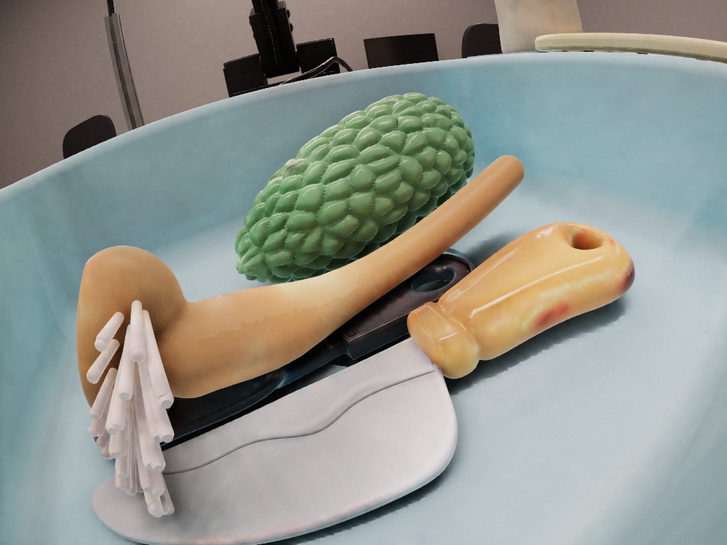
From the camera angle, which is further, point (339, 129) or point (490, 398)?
point (339, 129)

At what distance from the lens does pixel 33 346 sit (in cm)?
7.4

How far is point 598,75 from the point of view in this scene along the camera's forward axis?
0.100m

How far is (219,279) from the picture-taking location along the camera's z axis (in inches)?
4.88

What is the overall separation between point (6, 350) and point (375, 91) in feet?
0.573

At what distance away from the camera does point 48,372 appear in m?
0.077

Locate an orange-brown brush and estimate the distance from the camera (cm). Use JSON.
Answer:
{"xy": [136, 335], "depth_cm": 3.8}

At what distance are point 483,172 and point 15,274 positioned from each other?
0.144 metres

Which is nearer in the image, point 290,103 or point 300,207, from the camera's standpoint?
point 300,207

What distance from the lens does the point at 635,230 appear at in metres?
0.102

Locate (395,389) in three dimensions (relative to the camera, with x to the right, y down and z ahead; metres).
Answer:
(0.005, 0.020, 0.060)

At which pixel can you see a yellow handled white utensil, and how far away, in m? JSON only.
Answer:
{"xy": [233, 470], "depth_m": 0.051}

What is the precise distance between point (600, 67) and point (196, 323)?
0.476 ft

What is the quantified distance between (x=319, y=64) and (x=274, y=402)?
1.011 ft

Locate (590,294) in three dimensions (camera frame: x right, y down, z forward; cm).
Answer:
(4.7, 0.5, 6.6)

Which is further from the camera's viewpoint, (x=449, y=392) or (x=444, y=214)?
(x=444, y=214)

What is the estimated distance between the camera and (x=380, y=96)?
6.39 inches

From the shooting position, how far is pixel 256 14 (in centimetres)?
24.0

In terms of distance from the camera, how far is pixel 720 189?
0.074 m
